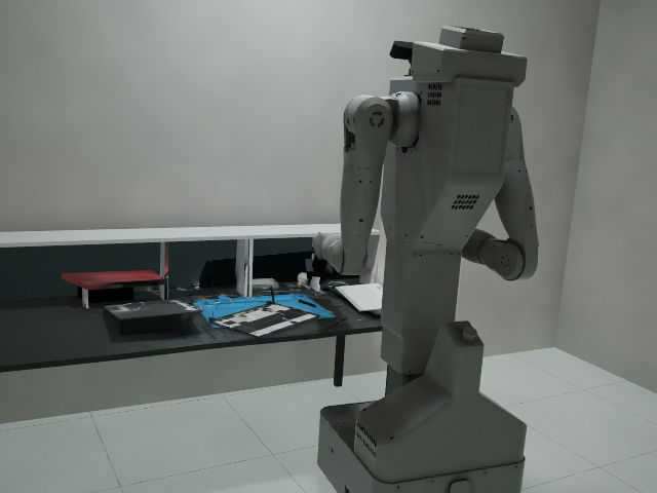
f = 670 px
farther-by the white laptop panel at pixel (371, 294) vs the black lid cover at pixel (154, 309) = 0.5 meters
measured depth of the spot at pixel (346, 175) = 1.9 meters
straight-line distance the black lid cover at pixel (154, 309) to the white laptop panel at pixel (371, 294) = 0.9 meters
